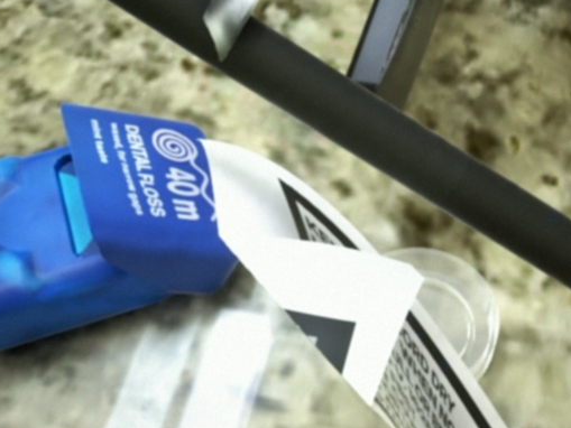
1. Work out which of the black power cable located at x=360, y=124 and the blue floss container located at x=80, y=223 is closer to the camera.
The black power cable is the nearer one.
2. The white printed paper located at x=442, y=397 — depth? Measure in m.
Close to 0.159 m.
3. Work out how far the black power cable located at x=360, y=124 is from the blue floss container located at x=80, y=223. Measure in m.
~0.095 m
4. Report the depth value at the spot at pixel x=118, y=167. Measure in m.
About 0.202 m.
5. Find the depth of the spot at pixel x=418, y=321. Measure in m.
It's 0.160 m away.
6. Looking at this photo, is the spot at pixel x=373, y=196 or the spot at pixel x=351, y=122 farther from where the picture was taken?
Farther: the spot at pixel x=373, y=196
